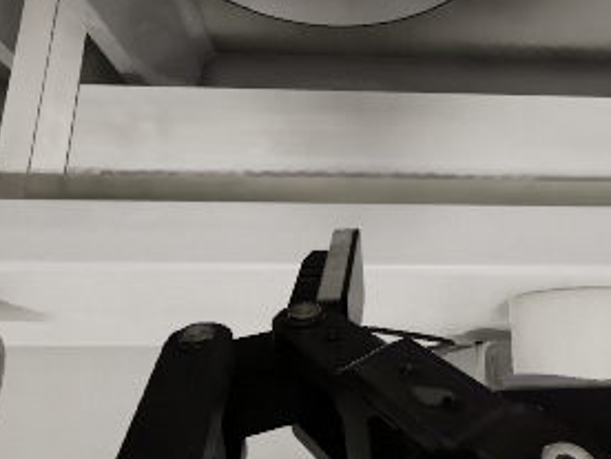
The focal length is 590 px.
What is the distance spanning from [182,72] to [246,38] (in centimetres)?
5.4

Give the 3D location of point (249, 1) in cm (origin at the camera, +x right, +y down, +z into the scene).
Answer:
(-3.4, -14.3, 37.8)

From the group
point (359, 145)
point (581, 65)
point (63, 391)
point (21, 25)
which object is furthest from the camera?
point (63, 391)

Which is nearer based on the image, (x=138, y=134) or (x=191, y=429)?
(x=191, y=429)

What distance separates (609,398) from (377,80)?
1.314 ft

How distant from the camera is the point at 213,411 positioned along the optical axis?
0.295 ft

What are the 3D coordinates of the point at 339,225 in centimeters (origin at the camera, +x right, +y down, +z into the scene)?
(1.8, -0.2, 29.3)

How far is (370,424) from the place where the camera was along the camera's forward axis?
90 mm

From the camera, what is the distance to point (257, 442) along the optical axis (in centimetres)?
82.6

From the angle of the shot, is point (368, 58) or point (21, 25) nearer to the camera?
point (21, 25)

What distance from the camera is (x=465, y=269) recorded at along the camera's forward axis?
28.3 cm

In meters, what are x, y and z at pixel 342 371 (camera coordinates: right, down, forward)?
(0.006, 0.022, 0.092)

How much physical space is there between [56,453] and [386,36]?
0.71m

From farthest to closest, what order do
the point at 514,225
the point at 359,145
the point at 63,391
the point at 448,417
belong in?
the point at 63,391 → the point at 359,145 → the point at 514,225 → the point at 448,417

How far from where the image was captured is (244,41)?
454mm

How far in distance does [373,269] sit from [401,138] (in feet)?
0.28

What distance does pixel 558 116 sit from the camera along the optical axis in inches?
12.74

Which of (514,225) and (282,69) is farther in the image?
(282,69)

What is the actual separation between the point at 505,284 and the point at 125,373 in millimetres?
675

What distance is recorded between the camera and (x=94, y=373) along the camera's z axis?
87.0 cm

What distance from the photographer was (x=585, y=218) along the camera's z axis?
0.28 metres

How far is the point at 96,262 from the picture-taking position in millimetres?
300

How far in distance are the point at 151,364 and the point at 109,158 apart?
57.9 cm
